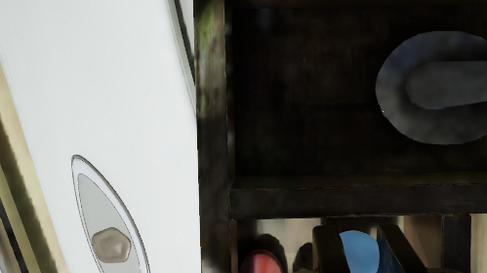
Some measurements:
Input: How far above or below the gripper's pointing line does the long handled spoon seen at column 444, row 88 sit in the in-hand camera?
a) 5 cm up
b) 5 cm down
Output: a
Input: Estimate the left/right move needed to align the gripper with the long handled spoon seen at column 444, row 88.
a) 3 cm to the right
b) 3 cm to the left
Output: a
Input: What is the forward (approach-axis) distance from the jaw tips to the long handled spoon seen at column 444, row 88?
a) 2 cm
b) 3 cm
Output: a
